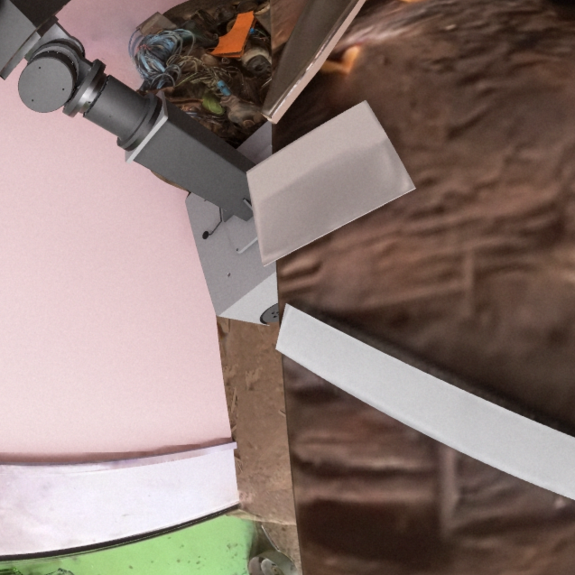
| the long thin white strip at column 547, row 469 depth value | 39mm. |
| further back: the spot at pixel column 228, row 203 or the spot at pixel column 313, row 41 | The spot at pixel column 228, row 203. |
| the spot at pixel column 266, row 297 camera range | 936mm. |
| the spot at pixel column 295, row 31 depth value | 87mm. |
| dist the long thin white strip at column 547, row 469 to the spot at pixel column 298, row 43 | 126mm. |
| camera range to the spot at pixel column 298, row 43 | 85mm. |
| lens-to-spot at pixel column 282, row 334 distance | 76mm. |
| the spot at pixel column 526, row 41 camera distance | 53mm. |
